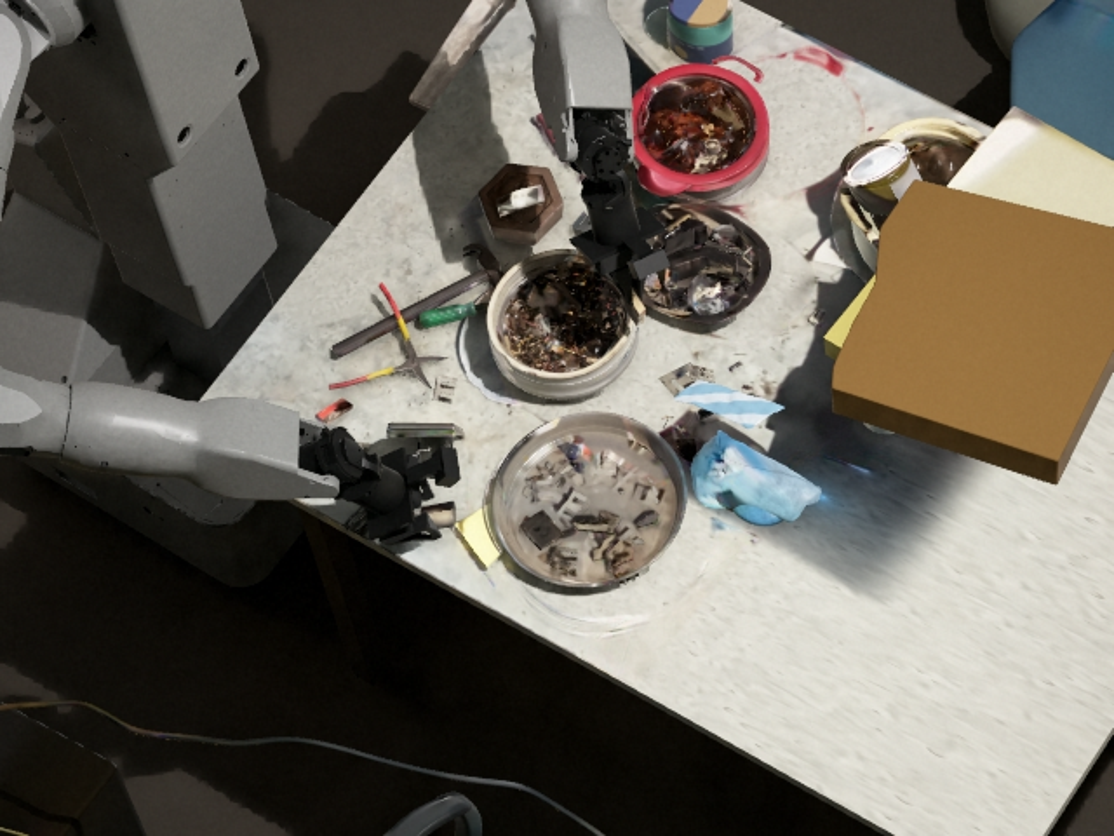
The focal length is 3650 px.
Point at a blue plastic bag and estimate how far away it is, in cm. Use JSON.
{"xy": [721, 483], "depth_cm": 448.5}
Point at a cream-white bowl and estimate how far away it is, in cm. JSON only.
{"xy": [503, 289], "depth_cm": 462.1}
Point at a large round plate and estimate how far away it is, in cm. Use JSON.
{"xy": [629, 464], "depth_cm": 454.9}
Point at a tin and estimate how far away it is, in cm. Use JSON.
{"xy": [867, 178], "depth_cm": 457.3}
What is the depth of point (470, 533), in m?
4.51
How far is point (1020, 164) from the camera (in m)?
4.55
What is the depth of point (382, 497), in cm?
441.6
